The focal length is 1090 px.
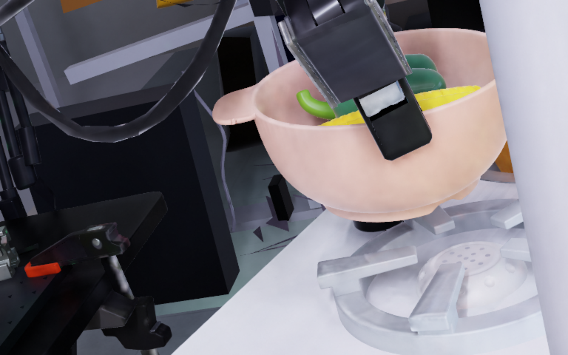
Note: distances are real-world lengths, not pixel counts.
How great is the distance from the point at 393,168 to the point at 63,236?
726 millimetres

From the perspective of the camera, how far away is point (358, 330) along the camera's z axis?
0.493 meters

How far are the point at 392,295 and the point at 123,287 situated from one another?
509 millimetres

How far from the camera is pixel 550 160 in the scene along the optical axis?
0.731 feet

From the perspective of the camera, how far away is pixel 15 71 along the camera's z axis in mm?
416

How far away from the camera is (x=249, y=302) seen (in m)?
0.560

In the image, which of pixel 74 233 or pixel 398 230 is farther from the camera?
pixel 74 233

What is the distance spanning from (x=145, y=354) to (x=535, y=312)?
0.621 meters

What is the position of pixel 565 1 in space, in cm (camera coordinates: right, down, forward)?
(5.4, -3.4, 20.9)

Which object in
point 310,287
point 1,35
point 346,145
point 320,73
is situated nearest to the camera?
point 320,73

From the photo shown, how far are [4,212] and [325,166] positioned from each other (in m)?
0.829

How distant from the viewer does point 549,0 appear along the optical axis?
20.9 centimetres

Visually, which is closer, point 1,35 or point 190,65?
point 190,65

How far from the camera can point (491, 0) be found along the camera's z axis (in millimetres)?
216

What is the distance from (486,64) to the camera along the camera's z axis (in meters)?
0.513

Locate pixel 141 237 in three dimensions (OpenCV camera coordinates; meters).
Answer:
(-0.141, 0.060, 1.080)

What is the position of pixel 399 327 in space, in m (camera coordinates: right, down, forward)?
(0.051, 0.066, 0.477)

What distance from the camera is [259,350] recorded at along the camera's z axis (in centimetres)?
51.3

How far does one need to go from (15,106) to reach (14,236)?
0.144 meters

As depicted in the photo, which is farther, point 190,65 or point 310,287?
point 310,287

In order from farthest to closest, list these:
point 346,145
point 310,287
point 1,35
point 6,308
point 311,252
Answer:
point 1,35 → point 6,308 → point 311,252 → point 310,287 → point 346,145

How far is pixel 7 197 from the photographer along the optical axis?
121.5 cm

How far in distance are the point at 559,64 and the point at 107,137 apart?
0.608 feet
